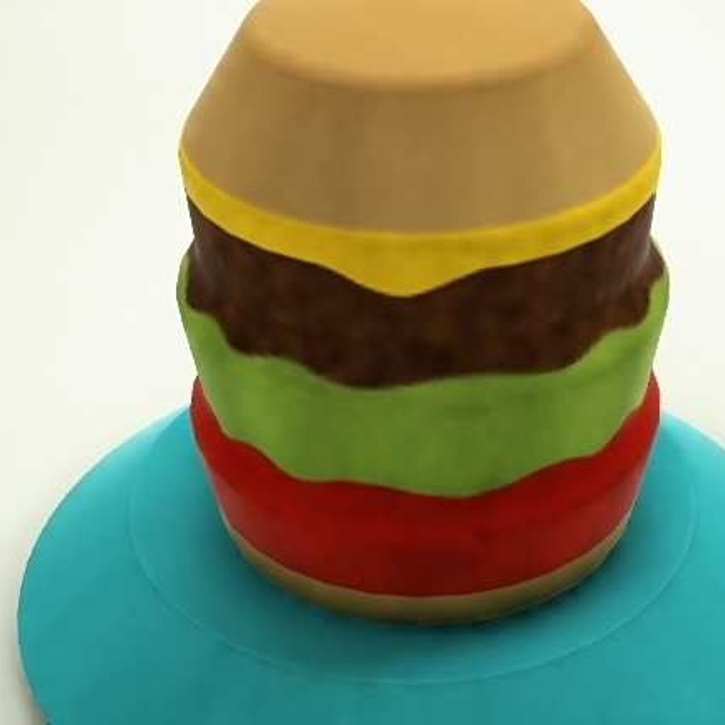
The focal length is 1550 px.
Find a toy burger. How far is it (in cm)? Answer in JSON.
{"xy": [341, 289], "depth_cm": 14.4}
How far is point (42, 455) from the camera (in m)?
0.218
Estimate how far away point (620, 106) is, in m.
0.151
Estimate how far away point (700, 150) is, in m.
0.303
